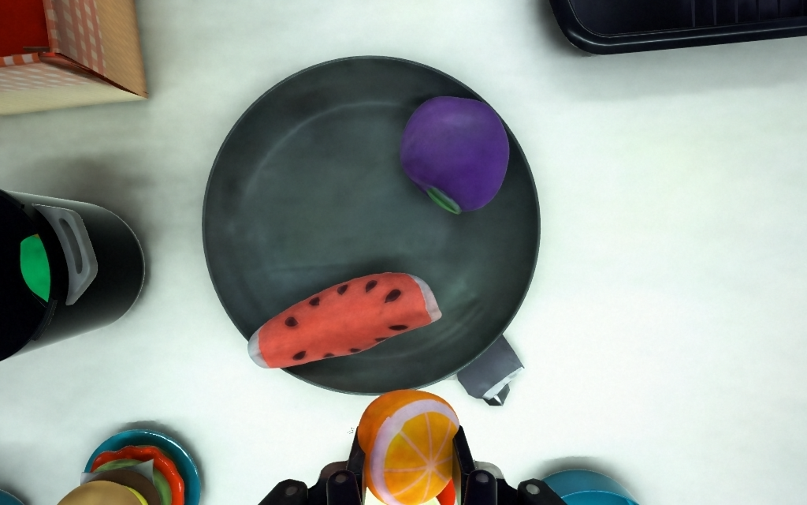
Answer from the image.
Operator: how long is the watermelon slice at (343, 325) actually, not in the image
[A] 7.3 inches [B] 3.5 inches [C] 2.4 inches [D] 5.0 inches
Robot: D
Operator: How wide should I open the fingers to get around the purple plush eggplant?
[A] 5.2 inches [B] 3.0 inches
Robot: B
Operator: What's the actual width across the watermelon slice at (343, 325)?
[A] 2.0 inches [B] 1.0 inches
Robot: A
Operator: Hey, which is nearer the camera, the watermelon slice at (343, 325) or the halved orange at (399, 428)?
[A] the watermelon slice [B] the halved orange
Robot: B
Operator: What depth does the camera see the purple plush eggplant at?
[A] 7.9 inches [B] 15.8 inches
Robot: A
